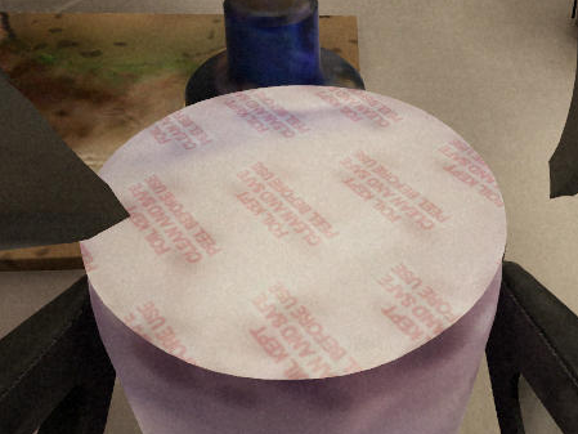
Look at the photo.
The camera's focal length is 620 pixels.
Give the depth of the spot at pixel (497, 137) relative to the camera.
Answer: 27.3 cm
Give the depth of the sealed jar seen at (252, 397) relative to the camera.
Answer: 7.3 cm
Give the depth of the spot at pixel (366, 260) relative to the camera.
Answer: 8.2 cm
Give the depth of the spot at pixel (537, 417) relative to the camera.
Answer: 9.5 cm
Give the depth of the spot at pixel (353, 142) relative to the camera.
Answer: 10.1 cm
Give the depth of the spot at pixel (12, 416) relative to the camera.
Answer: 7.7 cm
